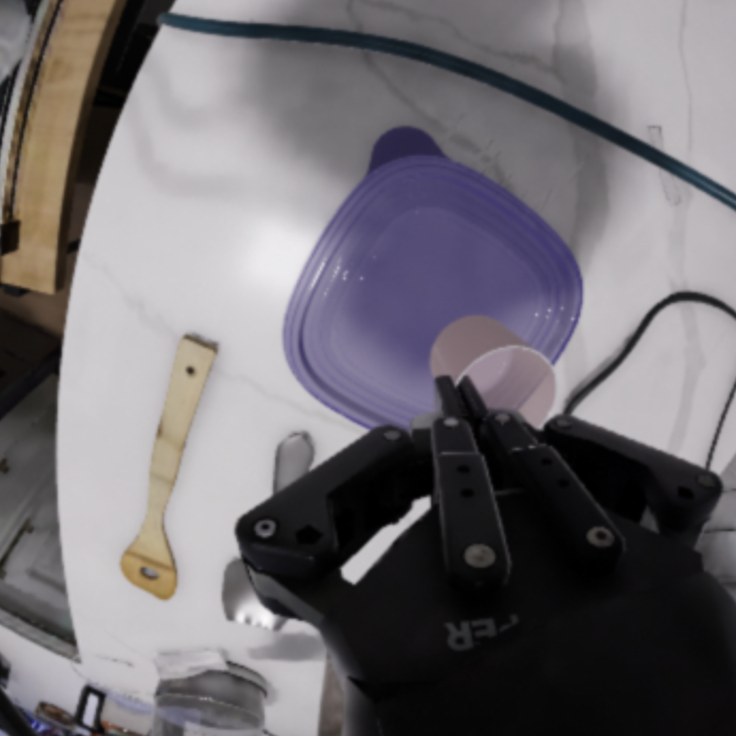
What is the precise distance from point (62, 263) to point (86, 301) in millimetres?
275

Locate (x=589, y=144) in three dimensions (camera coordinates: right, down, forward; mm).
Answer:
(136, -138, 205)

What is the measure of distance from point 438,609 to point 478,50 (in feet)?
0.83

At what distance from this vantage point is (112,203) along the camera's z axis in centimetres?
20.2

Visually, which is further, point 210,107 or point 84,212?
point 84,212

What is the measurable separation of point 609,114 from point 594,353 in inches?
6.50

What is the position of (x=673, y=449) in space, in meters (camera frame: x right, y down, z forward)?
(0.292, 0.077, 0.319)

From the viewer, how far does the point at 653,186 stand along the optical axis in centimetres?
21.6

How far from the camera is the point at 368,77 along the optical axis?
186 mm

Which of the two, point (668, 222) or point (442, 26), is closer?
point (442, 26)

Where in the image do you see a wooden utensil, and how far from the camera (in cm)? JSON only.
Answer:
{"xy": [167, 449], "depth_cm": 26.8}

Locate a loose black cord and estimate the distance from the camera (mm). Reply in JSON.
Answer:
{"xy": [690, 295], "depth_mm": 247}

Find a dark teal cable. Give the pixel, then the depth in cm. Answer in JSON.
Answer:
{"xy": [474, 71], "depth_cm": 15.0}

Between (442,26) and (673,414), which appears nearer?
(442,26)

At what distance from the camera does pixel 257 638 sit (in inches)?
15.70

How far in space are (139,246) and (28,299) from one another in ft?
4.41

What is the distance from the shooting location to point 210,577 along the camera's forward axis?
343 millimetres

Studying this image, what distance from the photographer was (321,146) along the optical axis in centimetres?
20.2

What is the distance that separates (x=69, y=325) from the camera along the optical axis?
9.09 inches

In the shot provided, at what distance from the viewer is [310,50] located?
177mm
